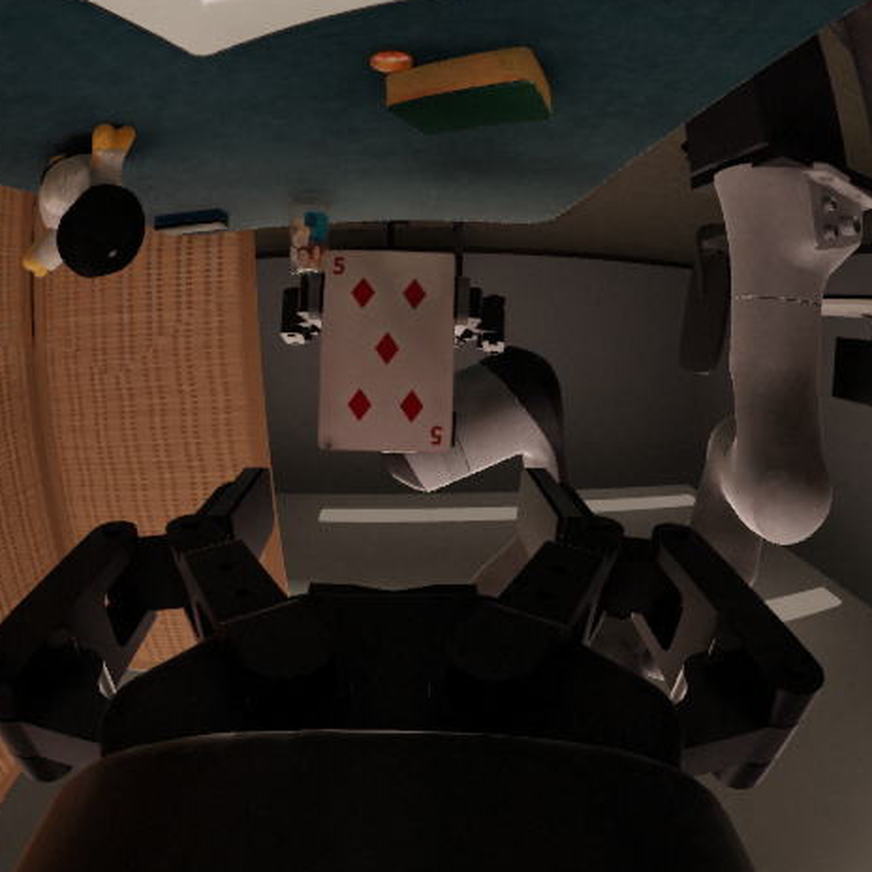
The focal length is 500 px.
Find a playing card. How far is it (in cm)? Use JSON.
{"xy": [403, 337], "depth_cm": 20.6}
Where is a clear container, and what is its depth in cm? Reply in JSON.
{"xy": [311, 220], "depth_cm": 64.6}
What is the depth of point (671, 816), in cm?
2.1
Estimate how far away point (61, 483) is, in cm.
92.0
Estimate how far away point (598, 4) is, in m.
0.19
